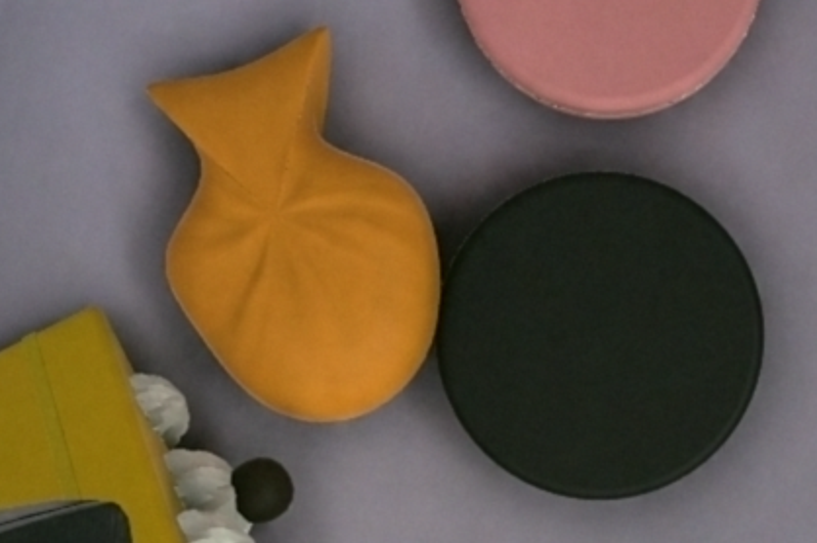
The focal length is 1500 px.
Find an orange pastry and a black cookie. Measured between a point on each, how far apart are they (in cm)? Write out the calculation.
Orange pastry: pixel (317, 340), depth ≈ 20.3 cm
Black cookie: pixel (554, 350), depth ≈ 21.0 cm
Gap across the image ≈ 3.2 cm
Depth gap = 21.0 − 20.3 = 0.7 cm
Distance = √(gap across the image² + depth gap²) = √(3.2² + 0.7²) = 3.3 cm
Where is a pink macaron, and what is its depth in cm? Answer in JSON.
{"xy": [636, 6], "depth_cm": 21.0}
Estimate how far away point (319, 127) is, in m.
0.219
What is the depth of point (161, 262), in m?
0.221
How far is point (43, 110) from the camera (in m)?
0.220
